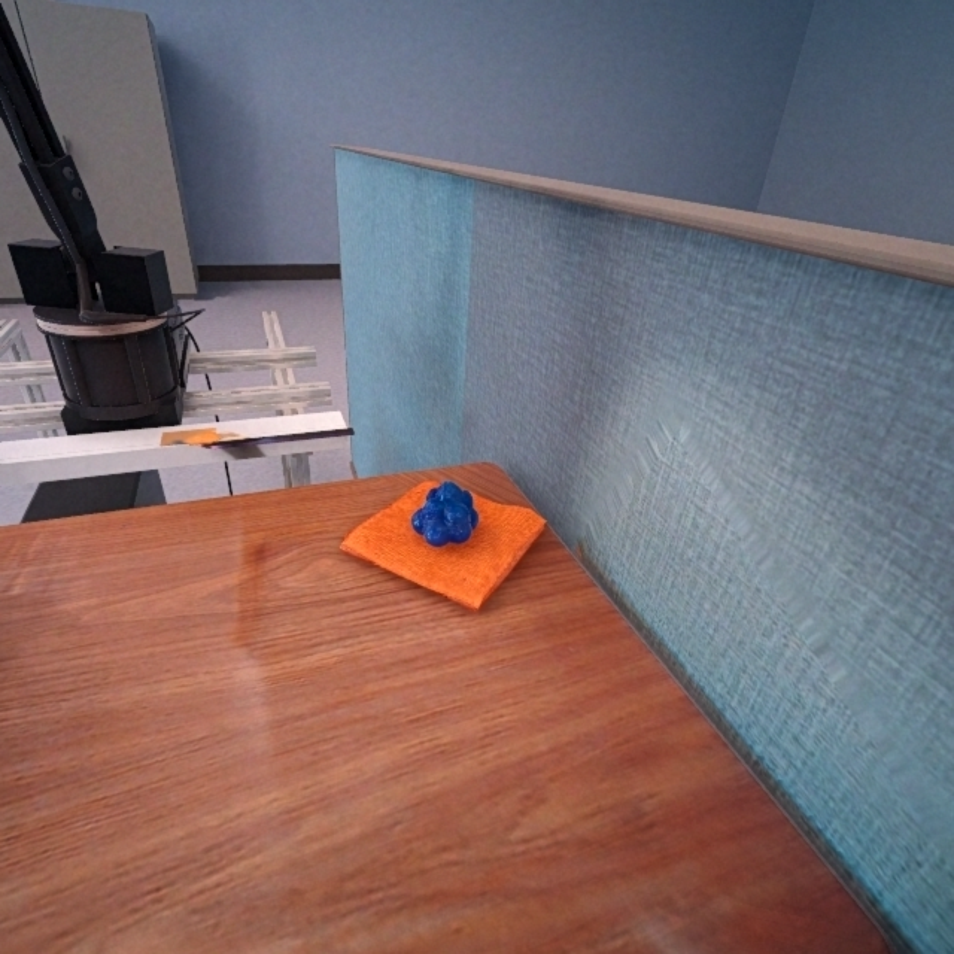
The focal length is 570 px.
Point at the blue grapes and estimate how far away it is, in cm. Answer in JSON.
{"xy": [443, 516], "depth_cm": 37.8}
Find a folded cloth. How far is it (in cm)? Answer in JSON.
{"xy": [450, 568], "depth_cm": 36.6}
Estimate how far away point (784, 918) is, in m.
0.214
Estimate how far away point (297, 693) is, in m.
0.286
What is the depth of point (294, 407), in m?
0.604
